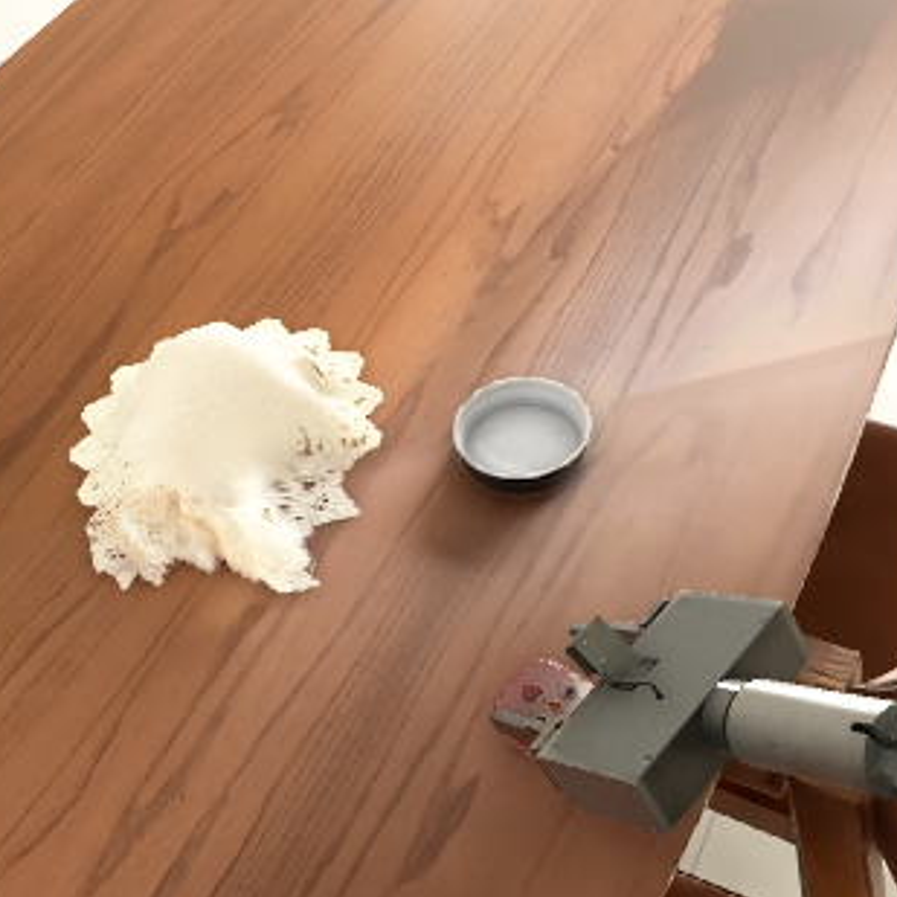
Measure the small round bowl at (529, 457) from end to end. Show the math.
True size ≈ 11.2 cm
Opposite edges: (452, 436), (589, 436)
Size in the image = 589 - 452 = 137 px
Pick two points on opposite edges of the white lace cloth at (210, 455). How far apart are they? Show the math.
True size ≈ 25.9 cm
Opposite edges: (70, 453), (359, 458)
Size in the image = sqrt((359 - 70)^2 + (458 - 453)^2) = 289 px
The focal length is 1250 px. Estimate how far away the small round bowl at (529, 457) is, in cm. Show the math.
Depth = focal length * true size / size in the image = 1250 * 11.2 / 137 = 102.2 cm
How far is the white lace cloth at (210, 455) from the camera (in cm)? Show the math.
Depth = focal length * true size / size in the image = 1250 * 25.9 / 289 = 112.0 cm
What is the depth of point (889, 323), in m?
1.061
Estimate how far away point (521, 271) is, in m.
1.160
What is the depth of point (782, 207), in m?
1.164
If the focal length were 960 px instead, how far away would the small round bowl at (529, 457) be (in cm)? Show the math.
Depth = focal length * true size / size in the image = 960 * 11.2 / 137 = 78.5 cm
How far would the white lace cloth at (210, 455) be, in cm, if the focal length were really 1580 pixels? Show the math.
Depth = focal length * true size / size in the image = 1580 * 25.9 / 289 = 141.6 cm
